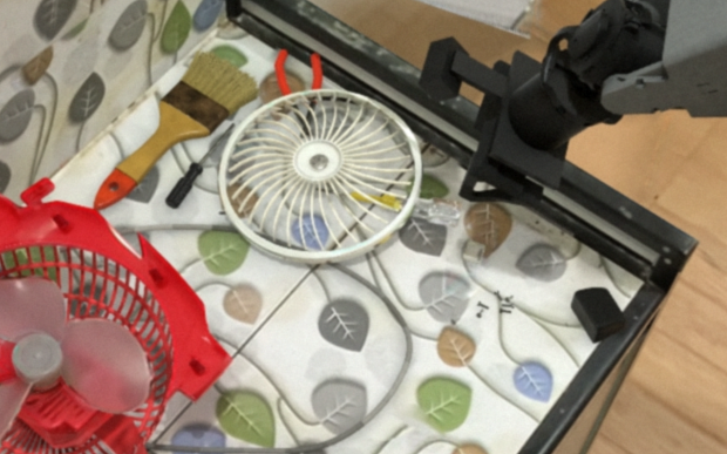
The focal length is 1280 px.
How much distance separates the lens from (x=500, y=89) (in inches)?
39.47

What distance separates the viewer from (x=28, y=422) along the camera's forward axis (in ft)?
3.444

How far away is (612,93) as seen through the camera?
89.9 cm

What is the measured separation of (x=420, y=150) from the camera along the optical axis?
1.204 metres

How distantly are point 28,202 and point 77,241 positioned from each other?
5.5 centimetres

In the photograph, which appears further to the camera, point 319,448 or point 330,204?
point 330,204

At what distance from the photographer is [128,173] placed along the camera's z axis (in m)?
1.196

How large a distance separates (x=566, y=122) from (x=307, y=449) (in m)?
0.347

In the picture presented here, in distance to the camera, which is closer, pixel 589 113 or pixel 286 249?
pixel 589 113

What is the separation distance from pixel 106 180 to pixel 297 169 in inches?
7.05

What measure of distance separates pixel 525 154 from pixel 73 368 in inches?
15.69

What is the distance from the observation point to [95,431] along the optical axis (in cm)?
102.0

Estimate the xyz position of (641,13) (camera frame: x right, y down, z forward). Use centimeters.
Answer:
(19.9, -15.2, 91.0)

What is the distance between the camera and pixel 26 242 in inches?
41.30

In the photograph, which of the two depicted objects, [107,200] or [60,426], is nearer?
[60,426]

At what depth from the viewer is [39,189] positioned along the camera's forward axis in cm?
107.1

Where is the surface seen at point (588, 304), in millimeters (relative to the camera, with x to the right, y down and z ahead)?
(198, 68, 1120)
